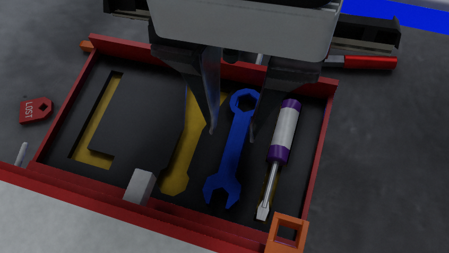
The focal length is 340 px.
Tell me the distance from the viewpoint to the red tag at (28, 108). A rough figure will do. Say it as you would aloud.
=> Forty-two centimetres.
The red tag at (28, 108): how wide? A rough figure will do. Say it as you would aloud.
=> Four centimetres.
